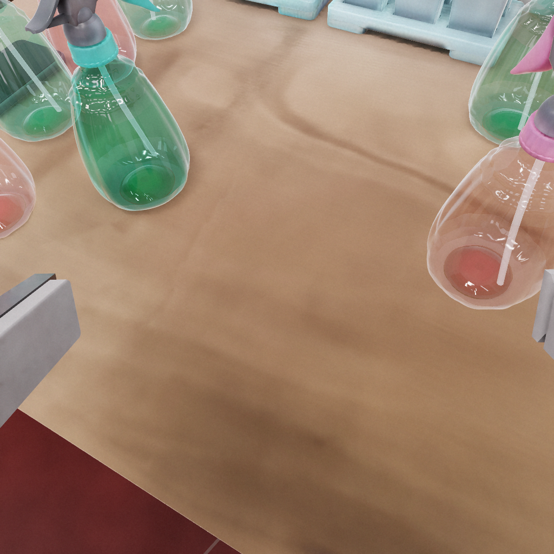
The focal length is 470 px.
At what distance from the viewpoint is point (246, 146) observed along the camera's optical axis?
0.458 meters

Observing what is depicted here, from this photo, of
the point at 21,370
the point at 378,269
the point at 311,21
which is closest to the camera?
the point at 21,370

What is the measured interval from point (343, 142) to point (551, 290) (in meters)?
0.404

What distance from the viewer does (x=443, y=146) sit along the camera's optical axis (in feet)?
1.456

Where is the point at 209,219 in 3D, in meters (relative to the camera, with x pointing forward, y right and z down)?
(0.410, -0.059, -0.050)

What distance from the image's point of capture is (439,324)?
0.344 metres

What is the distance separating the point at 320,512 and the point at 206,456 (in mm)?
78

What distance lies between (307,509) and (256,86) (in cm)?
41.4

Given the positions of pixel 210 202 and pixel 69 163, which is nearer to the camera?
pixel 210 202

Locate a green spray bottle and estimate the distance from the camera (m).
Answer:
(107, 119), 0.338 m

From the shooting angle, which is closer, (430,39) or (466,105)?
(466,105)

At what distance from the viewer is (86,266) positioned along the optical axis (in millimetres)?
388

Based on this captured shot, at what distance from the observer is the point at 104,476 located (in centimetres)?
101.3

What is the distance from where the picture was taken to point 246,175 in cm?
43.6

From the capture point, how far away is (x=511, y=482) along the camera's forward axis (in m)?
0.285

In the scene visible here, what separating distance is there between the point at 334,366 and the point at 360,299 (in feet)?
0.191

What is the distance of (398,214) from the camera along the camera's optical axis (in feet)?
1.320

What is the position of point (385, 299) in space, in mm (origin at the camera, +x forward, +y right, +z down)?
(358, 83, 17)
